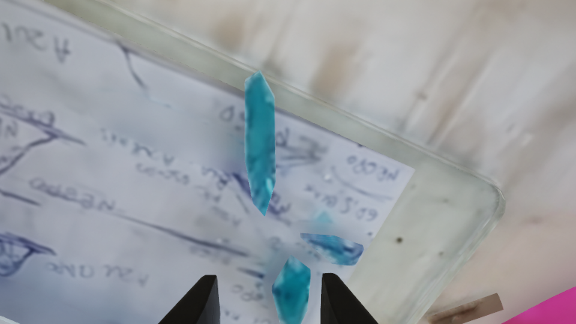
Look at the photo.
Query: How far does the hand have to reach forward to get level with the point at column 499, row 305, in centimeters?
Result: roughly 6.2 centimeters
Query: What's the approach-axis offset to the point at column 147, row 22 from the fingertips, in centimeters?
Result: roughly 6.0 centimeters
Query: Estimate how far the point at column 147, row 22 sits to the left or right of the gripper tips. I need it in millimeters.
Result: left by 35 millimeters
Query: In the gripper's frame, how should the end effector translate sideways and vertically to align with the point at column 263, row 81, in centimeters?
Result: left by 0.2 centimeters and up by 3.2 centimeters
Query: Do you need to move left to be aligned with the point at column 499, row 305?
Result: no
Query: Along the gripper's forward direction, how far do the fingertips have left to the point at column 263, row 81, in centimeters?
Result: roughly 5.7 centimeters
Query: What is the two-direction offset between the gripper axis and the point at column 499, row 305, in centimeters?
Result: right by 9.0 centimeters and down by 6.3 centimeters
